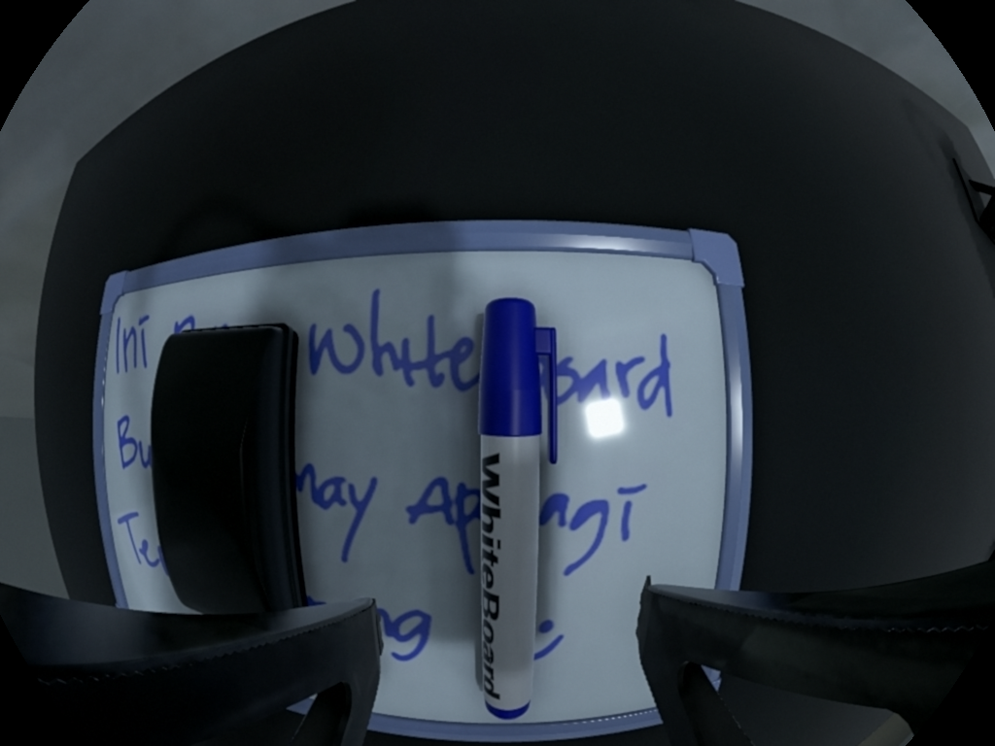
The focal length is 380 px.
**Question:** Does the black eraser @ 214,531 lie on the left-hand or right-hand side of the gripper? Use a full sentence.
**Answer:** Horizontally, the black eraser @ 214,531 is offset from the gripper to the left.

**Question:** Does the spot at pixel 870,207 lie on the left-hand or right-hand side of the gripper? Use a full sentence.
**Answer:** Horizontally, the spot at pixel 870,207 is offset from the gripper to the right.

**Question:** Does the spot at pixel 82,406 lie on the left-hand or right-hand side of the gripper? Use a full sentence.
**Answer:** Horizontally, the spot at pixel 82,406 is offset from the gripper to the left.

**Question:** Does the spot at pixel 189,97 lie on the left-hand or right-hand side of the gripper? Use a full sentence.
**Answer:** Horizontally, the spot at pixel 189,97 is offset from the gripper to the left.

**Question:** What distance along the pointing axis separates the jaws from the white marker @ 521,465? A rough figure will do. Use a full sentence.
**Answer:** Along the gripper's pointing direction, the white marker @ 521,465 lies ahead of the fingertips by 0.03 m.

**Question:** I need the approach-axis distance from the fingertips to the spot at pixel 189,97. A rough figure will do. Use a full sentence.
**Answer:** Looking down the gripper's axis, the fingertips are behind the spot at pixel 189,97 by 0.07 m.

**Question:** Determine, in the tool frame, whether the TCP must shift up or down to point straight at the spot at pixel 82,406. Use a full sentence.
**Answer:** To aim directly at the spot at pixel 82,406, the end effector must shift, in its own frame, up.

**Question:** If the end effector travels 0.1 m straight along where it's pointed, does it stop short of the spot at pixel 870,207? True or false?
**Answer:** False

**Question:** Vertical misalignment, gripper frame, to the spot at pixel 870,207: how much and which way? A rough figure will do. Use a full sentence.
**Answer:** The up/down offset of the spot at pixel 870,207 from the tool axis, in the tool frame, is 0.15 m up.

